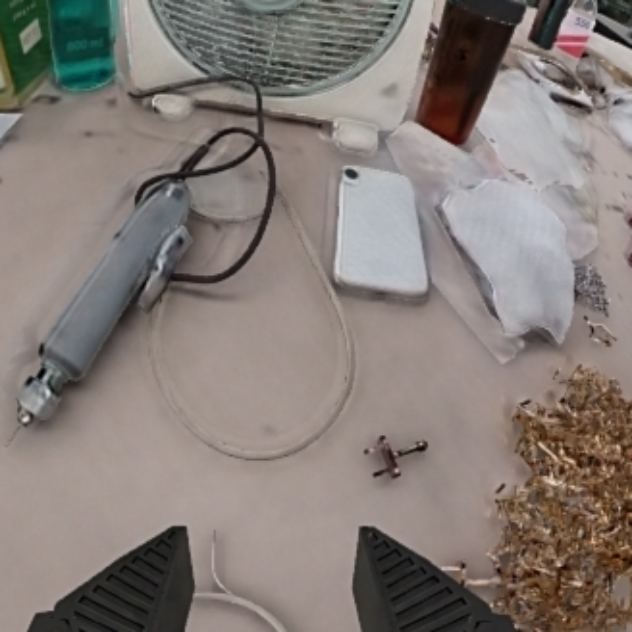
[request] Which is nearer in depth, the dark tumbler @ (453, 78) or the crumpled white sheet @ (513, 284)?
[reply] crumpled white sheet
[request] i need the depth for the spot at (20, 525)
Give it in centimeters. No need to be exact. Just the number.
[reply] 19
[request] For this image, determine the depth of the white phone @ (363, 232). Give it in centimeters. No need to be exact. Just the number.
[reply] 36
